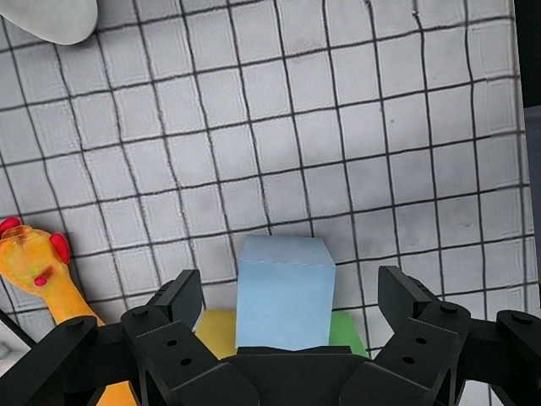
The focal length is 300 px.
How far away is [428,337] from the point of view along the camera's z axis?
0.241 ft

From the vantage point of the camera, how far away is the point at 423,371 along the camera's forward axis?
62 mm

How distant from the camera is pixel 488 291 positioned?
289mm

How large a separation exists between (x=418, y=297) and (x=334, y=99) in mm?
201

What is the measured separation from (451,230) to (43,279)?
0.36 meters

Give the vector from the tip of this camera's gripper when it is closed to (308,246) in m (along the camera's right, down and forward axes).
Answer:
(0.024, -0.002, 0.108)

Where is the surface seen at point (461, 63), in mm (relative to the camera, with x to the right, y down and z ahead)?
(166, -120, 258)

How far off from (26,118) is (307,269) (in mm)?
283

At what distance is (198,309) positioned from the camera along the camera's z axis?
0.14m

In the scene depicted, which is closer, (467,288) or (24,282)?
(24,282)

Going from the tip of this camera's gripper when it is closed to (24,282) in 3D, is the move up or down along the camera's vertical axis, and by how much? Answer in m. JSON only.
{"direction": "down", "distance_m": 0.029}

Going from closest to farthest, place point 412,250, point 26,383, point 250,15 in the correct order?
point 26,383 < point 250,15 < point 412,250

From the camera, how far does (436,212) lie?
278 mm

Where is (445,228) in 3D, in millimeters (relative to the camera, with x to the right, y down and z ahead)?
(164, 24, 280)

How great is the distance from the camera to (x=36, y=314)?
30.3 cm

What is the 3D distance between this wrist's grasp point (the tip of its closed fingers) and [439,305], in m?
0.07

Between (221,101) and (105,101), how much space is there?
10.5 cm

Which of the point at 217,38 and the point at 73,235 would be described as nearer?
the point at 217,38

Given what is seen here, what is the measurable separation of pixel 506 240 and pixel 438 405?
28.8cm

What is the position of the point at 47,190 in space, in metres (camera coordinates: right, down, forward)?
(-0.210, -0.012, 0.281)

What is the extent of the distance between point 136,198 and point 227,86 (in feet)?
0.44

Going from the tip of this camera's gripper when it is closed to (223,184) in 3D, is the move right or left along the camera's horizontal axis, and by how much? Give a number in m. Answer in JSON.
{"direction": "left", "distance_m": 0.053}

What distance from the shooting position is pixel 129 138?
0.27 metres

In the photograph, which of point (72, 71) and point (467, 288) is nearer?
point (72, 71)

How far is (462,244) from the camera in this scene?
28.2 cm

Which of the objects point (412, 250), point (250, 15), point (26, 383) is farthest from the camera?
point (412, 250)

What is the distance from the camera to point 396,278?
0.400 ft
